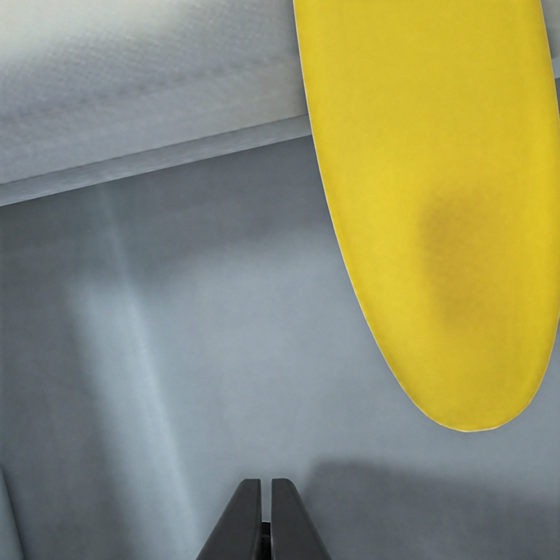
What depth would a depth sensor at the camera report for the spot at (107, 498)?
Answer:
4.8 inches
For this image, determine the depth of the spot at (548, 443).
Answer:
4.8 inches
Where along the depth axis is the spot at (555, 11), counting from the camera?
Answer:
2.8 inches
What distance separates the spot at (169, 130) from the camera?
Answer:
2.7 inches
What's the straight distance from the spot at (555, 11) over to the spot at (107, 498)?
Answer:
4.2 inches
